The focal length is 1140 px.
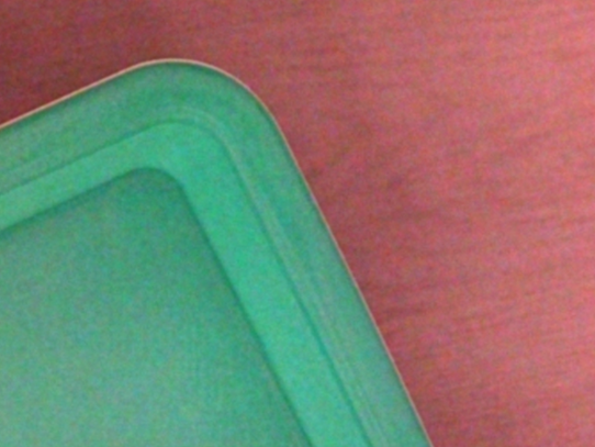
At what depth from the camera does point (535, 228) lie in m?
0.42

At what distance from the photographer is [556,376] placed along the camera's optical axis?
1.400 feet

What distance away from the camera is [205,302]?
0.40 metres

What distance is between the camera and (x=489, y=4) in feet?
1.32

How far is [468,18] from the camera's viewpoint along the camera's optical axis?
0.40m

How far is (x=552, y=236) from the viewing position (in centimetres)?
41.8

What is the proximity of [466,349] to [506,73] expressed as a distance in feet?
0.34

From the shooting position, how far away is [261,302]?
339 millimetres

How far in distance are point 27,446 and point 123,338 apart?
5.1 centimetres

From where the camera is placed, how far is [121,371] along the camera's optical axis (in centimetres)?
39.7

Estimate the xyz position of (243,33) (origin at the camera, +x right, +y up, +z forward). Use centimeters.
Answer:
(-1.9, 6.5, 39.3)

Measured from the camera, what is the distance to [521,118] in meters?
0.41

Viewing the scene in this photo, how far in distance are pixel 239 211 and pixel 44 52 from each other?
0.13 m

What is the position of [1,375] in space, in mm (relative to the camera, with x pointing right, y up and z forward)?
(-102, -52, 392)

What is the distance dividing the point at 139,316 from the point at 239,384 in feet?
0.14

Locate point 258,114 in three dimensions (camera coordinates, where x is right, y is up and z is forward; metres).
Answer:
(-0.009, 0.025, 0.265)

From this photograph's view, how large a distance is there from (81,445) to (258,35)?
0.511 ft

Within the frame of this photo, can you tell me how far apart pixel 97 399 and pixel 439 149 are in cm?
15.0
